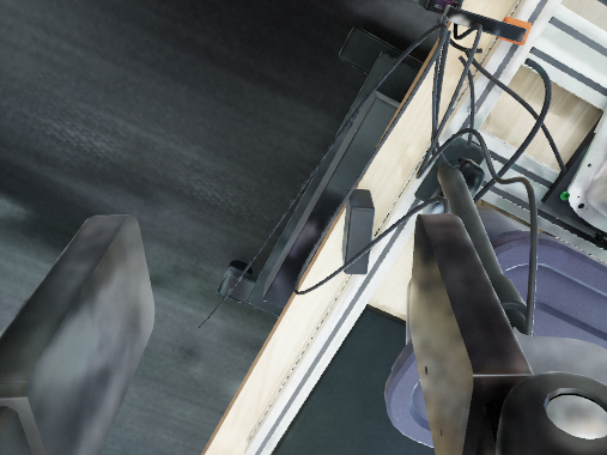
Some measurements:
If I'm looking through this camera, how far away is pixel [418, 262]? 0.086 m
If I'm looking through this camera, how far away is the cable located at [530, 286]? 0.397 m
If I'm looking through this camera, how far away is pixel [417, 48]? 1.410 m
